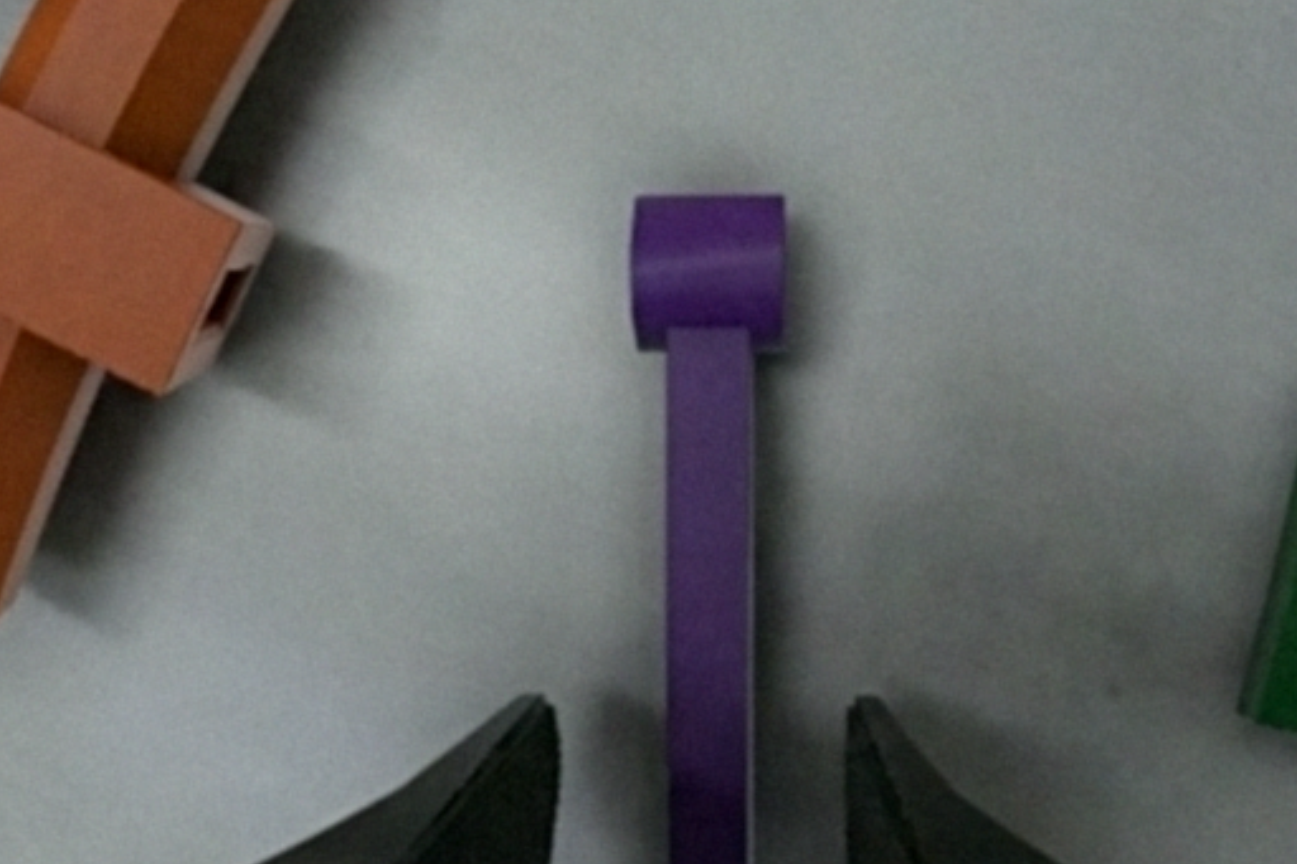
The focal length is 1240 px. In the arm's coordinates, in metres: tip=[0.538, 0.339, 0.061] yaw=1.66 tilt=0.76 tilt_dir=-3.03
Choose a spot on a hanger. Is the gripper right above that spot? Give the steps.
Hanger: at (13, 285)
Where the gripper would land: (694, 670)
Gap right in the picture ≈ -0.077 m
Gap up in the picture ≈ 0.047 m
Picture right, in the arm's axes = (cos(yaw), sin(yaw)) = (cos(1.66), sin(1.66)) = (-0.089, 0.996)
Picture up, in the arm's axes = (-sin(yaw), cos(yaw)) = (-0.996, -0.089)
Move = gap right × picture right + gap up × picture up = -0.077 × (-0.089, 0.996) + 0.047 × (-0.996, -0.089) = (-0.040, -0.081) m
Target = tip + move = (0.538, 0.339) + (-0.040, -0.081) = (0.498, 0.258) m
Length of the move = √((-0.040)² + (-0.081)²) = 0.090 m
Lined up (within 0.02 m)? 0.090 ≥ 0.02, so no
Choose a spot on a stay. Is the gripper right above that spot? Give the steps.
Stay: at (725, 254)
Where the gripper would land: (694, 670)
Gap right in the picture ≈ 0.004 m
Gap up in the picture ≈ 0.049 m
Picture right, in the arm's axes = (cos(yaw), sin(yaw)) = (cos(1.66), sin(1.66)) = (-0.089, 0.996)
Picture up, in the arm's axes = (-sin(yaw), cos(yaw)) = (-0.996, -0.089)
Move = gap right × picture right + gap up × picture up = 0.004 × (-0.089, 0.996) + 0.049 × (-0.996, -0.089) = (-0.049, 0.000) m
Target = tip + move = (0.538, 0.339) + (-0.049, 0.000) = (0.489, 0.339) m
Length of the move = √((-0.049)² + 0.000²) = 0.049 m
Lined up (within 0.02 m)? 0.049 ≥ 0.02, so no
